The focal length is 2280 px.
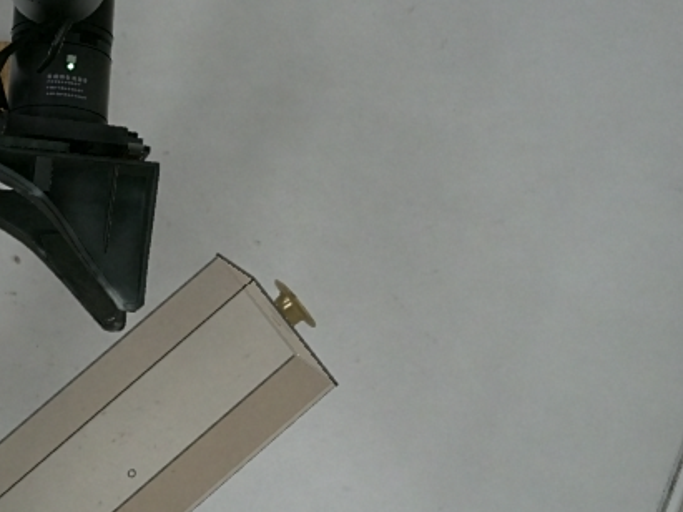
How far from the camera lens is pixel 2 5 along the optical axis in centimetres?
163.7

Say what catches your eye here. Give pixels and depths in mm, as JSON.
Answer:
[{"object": "translucent plastic box", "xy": [160, 428], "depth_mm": 1147}]

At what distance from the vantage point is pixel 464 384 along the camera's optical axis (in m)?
1.622

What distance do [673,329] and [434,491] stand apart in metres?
0.209

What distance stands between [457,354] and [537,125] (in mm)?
178

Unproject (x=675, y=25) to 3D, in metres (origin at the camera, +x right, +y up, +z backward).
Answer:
(0.244, 0.168, -1.676)

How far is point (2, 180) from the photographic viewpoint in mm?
1217

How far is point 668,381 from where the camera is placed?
1.635 meters

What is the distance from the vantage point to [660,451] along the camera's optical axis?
1627 mm

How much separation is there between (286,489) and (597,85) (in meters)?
0.371

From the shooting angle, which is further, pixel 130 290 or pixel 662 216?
pixel 662 216

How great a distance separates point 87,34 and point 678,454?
23.69 inches

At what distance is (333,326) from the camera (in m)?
1.621

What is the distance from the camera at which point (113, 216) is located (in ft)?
4.051

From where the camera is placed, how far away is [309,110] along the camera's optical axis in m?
1.643

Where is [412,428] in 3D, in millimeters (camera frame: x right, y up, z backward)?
(51, -122, -1615)

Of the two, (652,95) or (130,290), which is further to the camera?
(652,95)
